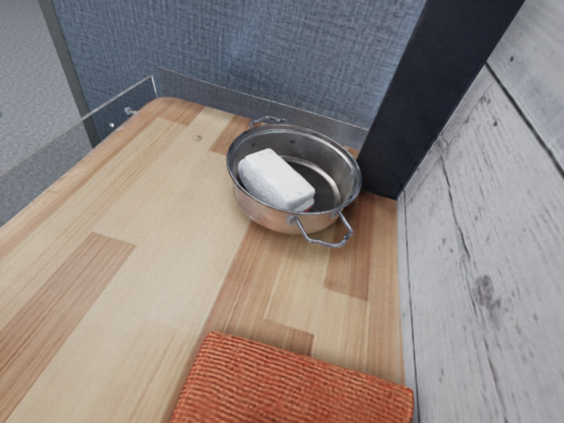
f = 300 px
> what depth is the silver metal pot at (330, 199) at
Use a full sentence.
Looking through the camera, the silver metal pot at (330, 199) is about 24.3 cm away.
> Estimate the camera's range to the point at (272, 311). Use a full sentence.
Looking through the camera, the point at (272, 311) is about 17.5 cm away.
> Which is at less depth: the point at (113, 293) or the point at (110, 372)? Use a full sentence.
Of the point at (113, 293) and the point at (110, 372), nearest the camera position is the point at (110, 372).
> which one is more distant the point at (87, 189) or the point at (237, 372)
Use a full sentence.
Of the point at (87, 189) and the point at (237, 372), the one farther from the camera is the point at (87, 189).
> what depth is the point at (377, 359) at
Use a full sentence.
The distance from the camera to the point at (377, 359) is 16.6 cm.
